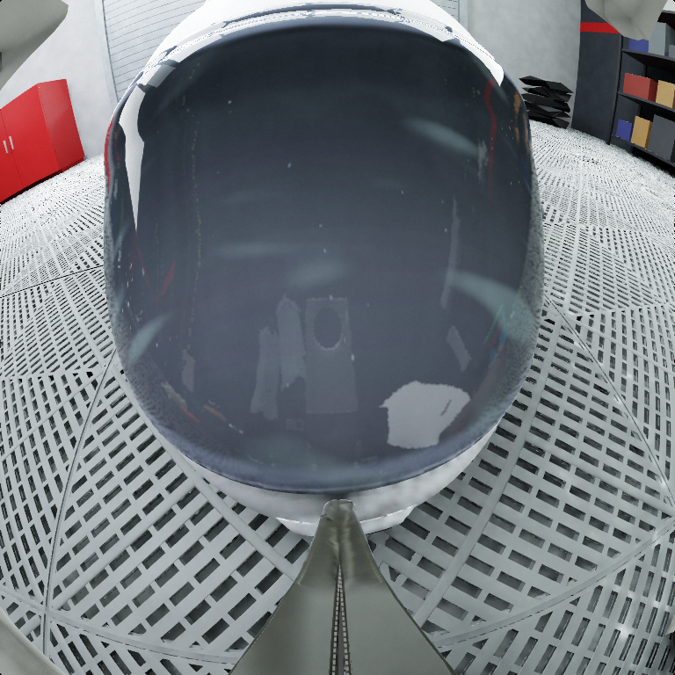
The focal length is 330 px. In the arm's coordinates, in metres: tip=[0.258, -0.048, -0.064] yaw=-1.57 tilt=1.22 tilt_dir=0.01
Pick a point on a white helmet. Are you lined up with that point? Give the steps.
White helmet: pixel (297, 252)
Where the gripper would land if lowered straight down: (341, 519)
Offset right in the picture ~ -0.006 m
Offset up in the picture ~ 0.041 m
Picture right, in the arm's axes = (cos(yaw), sin(yaw)) = (cos(-1.57), sin(-1.57)) = (0.001, -1.000)
Picture up, in the arm's axes = (-sin(yaw), cos(yaw)) = (1.000, 0.001)
Move = offset right * picture right + offset up * picture up = -0.006 * (0.001, -1.000) + 0.041 * (1.000, 0.001) = (0.041, 0.006) m
Goal = tip + move = (0.258, -0.048) + (0.041, 0.006) = (0.299, -0.042) m
Length of the move = sqrt(0.041**2 + 0.006**2) = 0.041 m
Lined up (within 0.02 m)? 0.041 >= 0.02, so no
